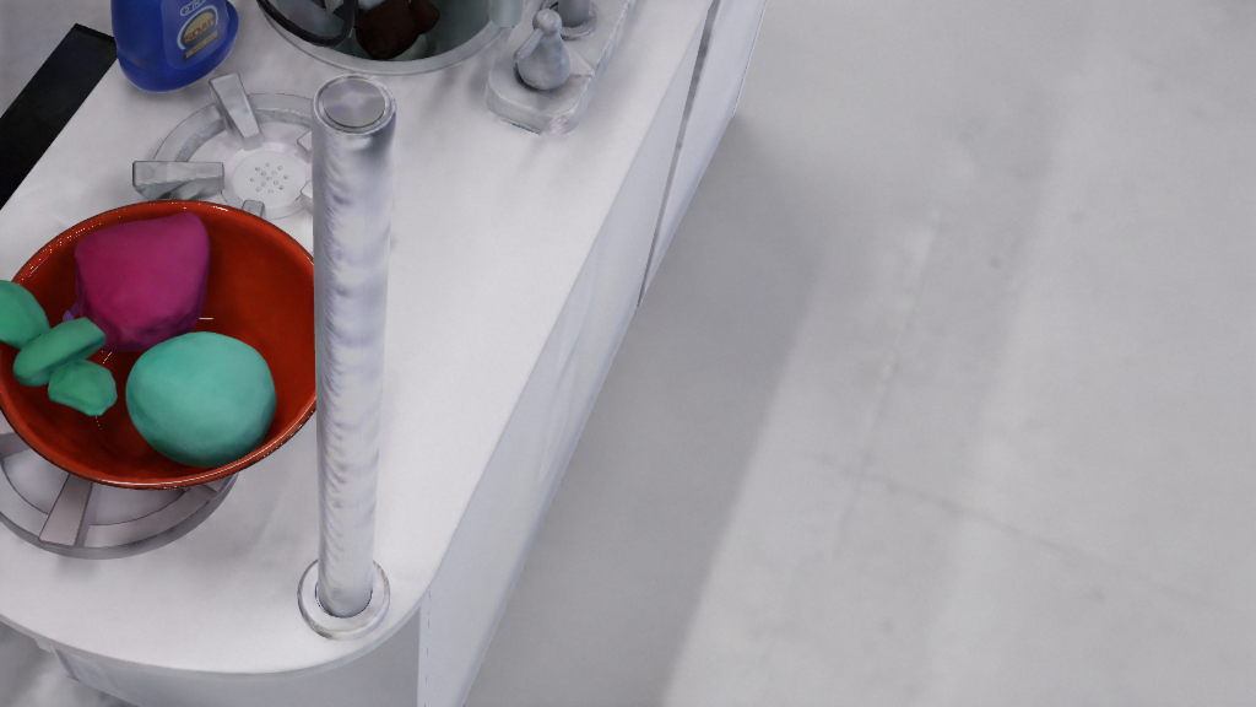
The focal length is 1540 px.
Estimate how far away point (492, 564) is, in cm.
101.7
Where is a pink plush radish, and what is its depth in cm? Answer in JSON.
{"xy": [144, 287], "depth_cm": 71.4}
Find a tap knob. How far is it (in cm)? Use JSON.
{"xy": [545, 58], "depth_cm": 88.6}
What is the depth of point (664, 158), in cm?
114.1
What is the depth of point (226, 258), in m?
0.774
